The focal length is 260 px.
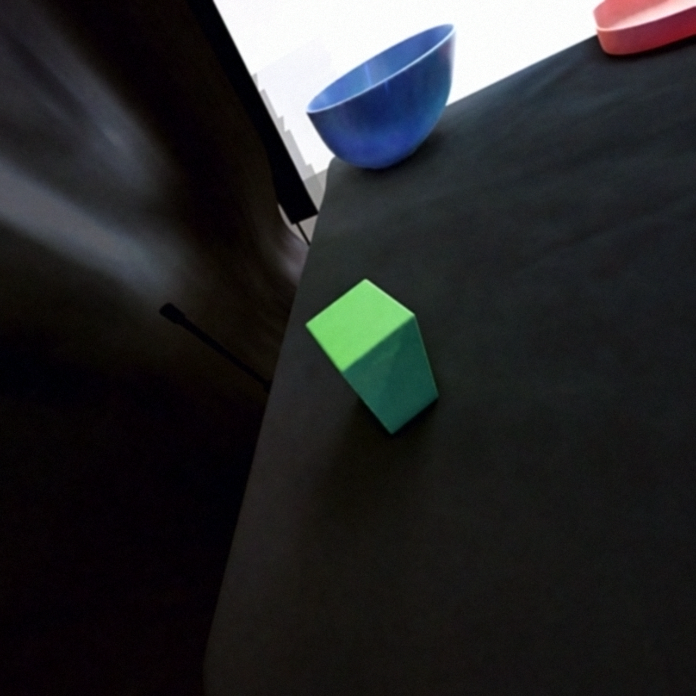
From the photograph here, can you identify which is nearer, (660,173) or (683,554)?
(683,554)

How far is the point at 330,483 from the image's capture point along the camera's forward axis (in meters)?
0.12

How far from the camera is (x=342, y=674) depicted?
0.276ft

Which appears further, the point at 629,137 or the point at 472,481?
the point at 629,137

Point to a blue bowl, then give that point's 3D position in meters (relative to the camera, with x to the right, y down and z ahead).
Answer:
(415, 89), at (0.055, -0.211, 0.214)

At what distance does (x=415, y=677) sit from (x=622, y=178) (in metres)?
0.26

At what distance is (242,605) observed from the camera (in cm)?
10.6

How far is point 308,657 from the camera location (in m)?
0.09

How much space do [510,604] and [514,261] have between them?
0.504 ft

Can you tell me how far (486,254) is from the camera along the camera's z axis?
0.530 ft

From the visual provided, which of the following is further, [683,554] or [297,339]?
[297,339]

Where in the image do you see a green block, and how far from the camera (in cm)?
(377, 327), 8.2 cm

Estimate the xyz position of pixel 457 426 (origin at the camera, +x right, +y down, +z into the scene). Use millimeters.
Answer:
(47, 34, 113)

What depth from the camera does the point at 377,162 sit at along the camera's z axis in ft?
0.89

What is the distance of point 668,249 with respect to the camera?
0.12m

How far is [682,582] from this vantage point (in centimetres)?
7.0

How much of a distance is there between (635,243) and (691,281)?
3.0cm

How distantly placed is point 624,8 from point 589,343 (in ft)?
1.36

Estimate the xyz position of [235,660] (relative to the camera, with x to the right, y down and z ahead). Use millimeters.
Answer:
(-41, 116, 97)
